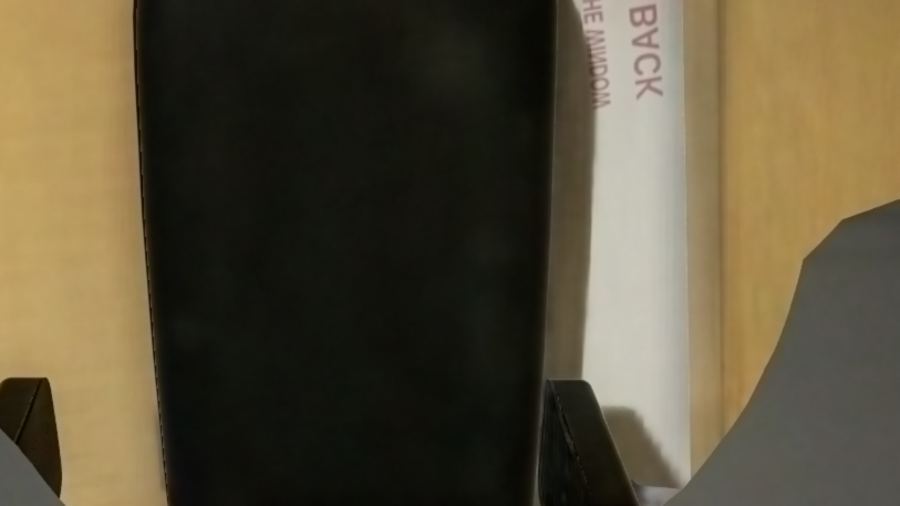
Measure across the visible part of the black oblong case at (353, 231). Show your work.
True size ≈ 6.3 cm
Edge pixels: (142, 231), (551, 231)
Size in the image = 551 − 142 = 409 px
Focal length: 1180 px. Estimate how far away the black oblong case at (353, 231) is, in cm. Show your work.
Depth = focal length × true size / size in the image = 1180 × 6.3 / 409 = 18.2 cm
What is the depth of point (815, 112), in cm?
17.7
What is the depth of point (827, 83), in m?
0.175
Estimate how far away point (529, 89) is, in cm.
17.5
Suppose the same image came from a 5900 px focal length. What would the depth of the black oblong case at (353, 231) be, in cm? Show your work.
Depth = focal length × true size / size in the image = 5900 × 6.3 / 409 = 90.9 cm
